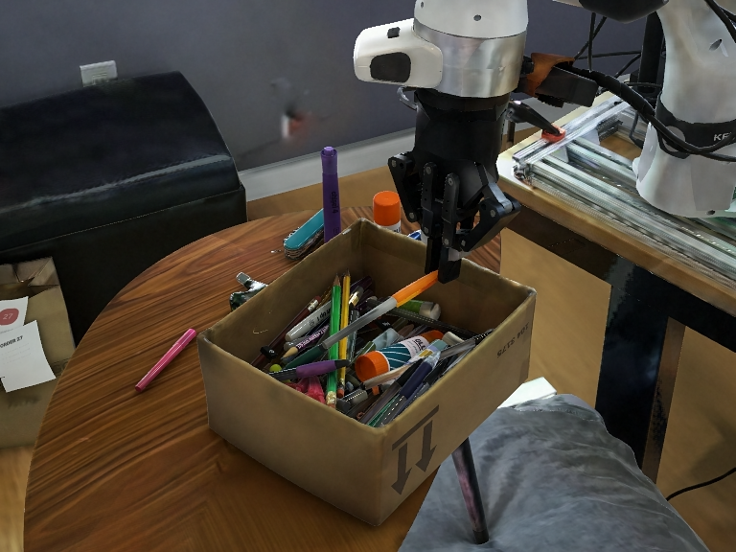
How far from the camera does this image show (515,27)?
888 millimetres

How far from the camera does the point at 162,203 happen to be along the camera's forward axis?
2.401 meters

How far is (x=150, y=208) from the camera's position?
94.23 inches

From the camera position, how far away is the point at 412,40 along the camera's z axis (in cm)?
90.3

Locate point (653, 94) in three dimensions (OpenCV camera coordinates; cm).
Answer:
(46.4, -29.5, 193.1)

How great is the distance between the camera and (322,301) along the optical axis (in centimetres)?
113.6

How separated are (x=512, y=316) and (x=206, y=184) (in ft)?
4.875

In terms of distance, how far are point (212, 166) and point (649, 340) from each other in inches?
41.16

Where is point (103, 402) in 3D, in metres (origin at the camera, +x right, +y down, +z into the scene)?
(-0.249, 0.118, 1.115)

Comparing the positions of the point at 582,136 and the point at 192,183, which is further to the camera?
the point at 192,183

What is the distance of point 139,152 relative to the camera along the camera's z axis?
8.027 ft

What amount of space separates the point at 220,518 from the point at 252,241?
1.308 feet

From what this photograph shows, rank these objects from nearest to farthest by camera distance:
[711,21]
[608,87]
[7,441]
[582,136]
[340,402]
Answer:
[608,87] → [340,402] → [711,21] → [582,136] → [7,441]

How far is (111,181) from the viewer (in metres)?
2.367

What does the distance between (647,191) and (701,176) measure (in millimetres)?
84

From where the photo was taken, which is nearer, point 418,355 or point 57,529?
point 57,529

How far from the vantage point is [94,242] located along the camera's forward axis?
238.3 centimetres
